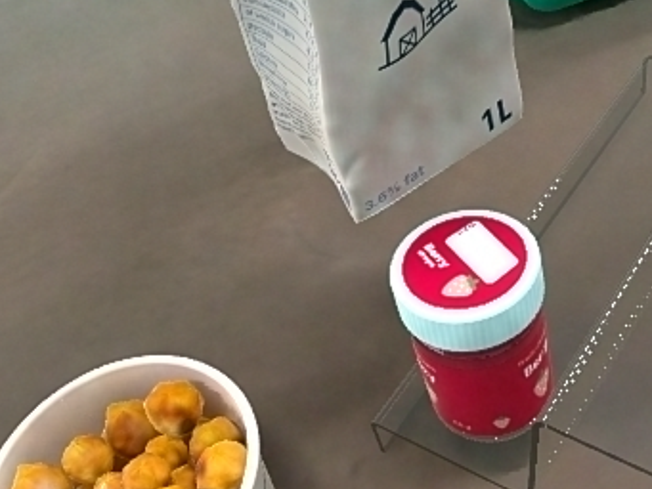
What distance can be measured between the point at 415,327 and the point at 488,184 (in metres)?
0.215

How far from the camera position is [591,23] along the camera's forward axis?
0.575m

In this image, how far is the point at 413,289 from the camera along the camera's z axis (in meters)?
0.294

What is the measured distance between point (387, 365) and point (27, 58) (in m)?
0.497

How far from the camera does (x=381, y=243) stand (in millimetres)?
480

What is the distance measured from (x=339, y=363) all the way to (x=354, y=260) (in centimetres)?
7.2

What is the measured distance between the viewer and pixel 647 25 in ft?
1.825

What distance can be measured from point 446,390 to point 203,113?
1.202ft

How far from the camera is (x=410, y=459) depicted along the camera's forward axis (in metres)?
0.377

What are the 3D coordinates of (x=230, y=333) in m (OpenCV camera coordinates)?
(-0.052, 0.049, 0.464)

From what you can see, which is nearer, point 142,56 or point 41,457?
point 41,457

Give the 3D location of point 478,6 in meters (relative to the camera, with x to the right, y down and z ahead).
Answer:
(0.050, -0.077, 0.273)

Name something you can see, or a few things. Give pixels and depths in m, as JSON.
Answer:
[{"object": "milk carton", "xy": [369, 41], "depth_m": 0.252}]

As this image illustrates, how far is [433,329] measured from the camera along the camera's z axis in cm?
28.8

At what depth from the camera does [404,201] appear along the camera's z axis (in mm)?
500

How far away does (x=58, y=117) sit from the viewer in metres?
0.674

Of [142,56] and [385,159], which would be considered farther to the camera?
[142,56]

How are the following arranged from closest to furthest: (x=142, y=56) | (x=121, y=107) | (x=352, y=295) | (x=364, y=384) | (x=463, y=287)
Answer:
(x=463, y=287) → (x=364, y=384) → (x=352, y=295) → (x=121, y=107) → (x=142, y=56)
